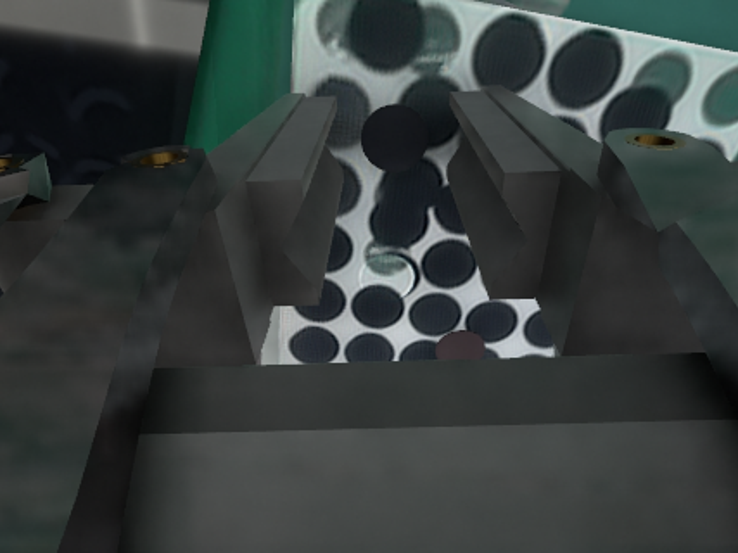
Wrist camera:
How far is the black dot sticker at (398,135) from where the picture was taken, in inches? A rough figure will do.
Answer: Approximately 4 in.
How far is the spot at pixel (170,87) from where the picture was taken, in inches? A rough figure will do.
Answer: Approximately 4 in.
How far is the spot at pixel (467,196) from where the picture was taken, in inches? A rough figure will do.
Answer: Approximately 4 in.
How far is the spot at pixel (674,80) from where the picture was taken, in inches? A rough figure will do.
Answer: Approximately 4 in.
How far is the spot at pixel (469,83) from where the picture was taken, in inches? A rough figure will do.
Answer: Approximately 4 in.
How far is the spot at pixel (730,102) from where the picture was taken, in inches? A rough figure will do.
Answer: Approximately 4 in.
